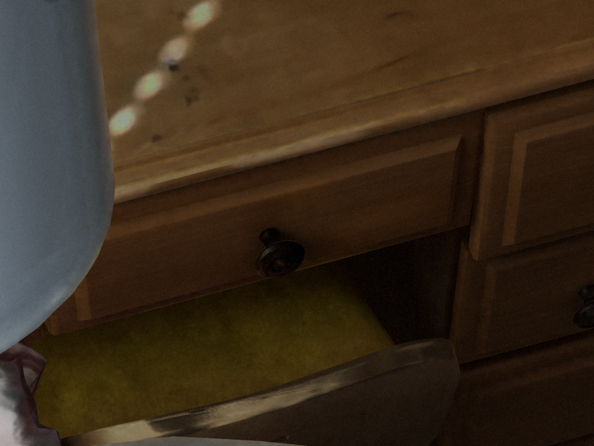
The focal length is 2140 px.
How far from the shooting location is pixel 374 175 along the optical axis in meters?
1.195

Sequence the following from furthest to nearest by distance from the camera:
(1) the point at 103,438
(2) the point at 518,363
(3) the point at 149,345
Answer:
(2) the point at 518,363
(3) the point at 149,345
(1) the point at 103,438

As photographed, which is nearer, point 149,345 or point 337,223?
point 337,223

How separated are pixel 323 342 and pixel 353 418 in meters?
0.297

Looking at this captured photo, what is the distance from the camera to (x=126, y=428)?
977 millimetres

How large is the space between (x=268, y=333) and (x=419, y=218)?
17.0 centimetres

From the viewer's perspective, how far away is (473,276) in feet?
4.405

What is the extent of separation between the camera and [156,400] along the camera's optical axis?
4.453 ft

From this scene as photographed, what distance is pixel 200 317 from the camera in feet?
4.511

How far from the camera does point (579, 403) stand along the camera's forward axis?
1.524m

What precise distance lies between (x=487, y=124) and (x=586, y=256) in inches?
7.64

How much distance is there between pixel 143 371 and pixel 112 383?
0.070ft

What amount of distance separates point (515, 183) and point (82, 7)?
77.1 cm

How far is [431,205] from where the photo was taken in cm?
123.7

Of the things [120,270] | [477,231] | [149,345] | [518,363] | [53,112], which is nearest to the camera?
[53,112]

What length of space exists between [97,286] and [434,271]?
0.915 ft

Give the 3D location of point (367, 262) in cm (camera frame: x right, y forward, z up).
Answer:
(5.2, 158.0, -2.9)

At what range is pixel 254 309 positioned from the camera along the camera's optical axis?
1.375m

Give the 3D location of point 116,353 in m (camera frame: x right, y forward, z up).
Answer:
(-0.115, 1.360, -0.083)

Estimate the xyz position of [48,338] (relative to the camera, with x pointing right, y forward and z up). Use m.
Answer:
(-0.158, 1.357, -0.074)

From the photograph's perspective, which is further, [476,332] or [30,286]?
[476,332]

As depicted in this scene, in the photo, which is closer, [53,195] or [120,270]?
[53,195]

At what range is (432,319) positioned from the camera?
143.3 cm
